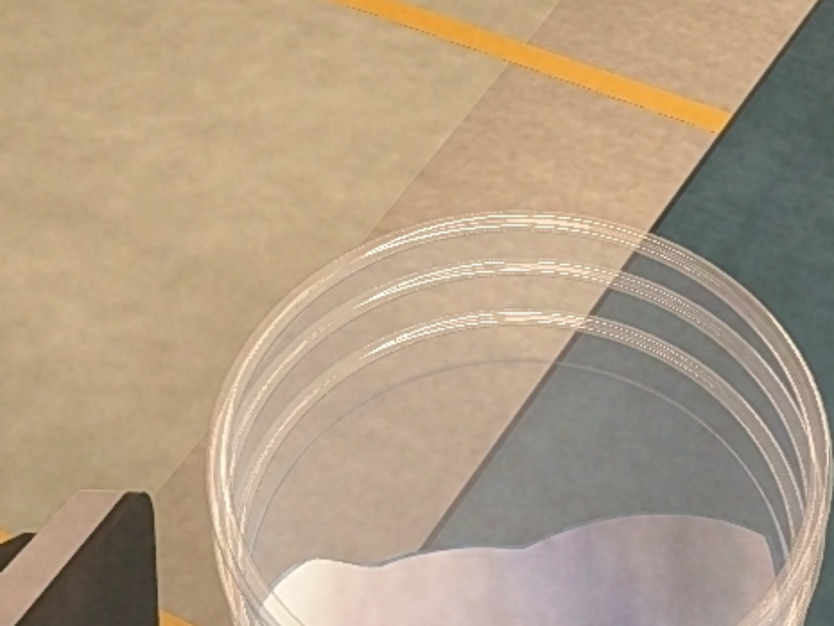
Does the clear plastic jar located at (429,582) lie left or right of the jaws? Reply in plain English. Answer: To bring the tool in line with the clear plastic jar located at (429,582), nudge it left.
Hey, is the hand aimed at pixel (777,69) to within about 5 cm? (Y/N) Answer: N
Up or down, and how much, to bring the fingers in line with the clear plastic jar located at (429,582) in the wrist camera picture? Reply in plain English. Answer: According to the wrist camera, the clear plastic jar located at (429,582) sits relative to the claw's center line at 1.1 cm down.
Check: pixel (693,199) lies to the left of the end effector? (Y/N) Answer: N
